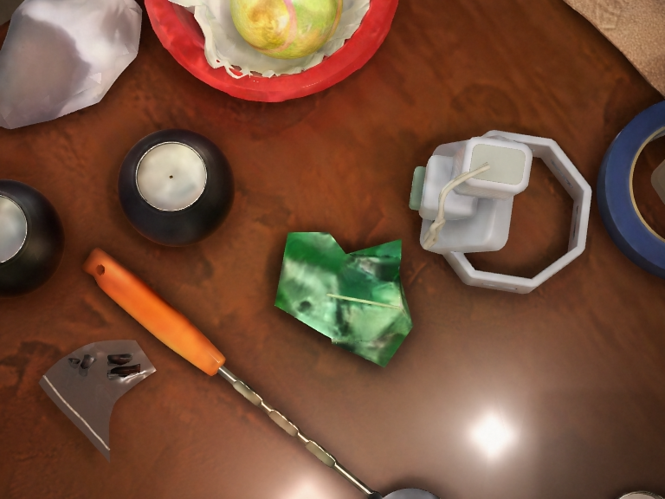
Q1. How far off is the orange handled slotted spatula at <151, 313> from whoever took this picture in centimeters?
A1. 71

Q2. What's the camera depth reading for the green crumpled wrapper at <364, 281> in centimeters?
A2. 72

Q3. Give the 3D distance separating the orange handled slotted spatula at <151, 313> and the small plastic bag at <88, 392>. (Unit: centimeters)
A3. 6

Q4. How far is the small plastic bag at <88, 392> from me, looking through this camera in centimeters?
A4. 70

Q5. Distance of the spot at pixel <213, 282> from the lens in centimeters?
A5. 73

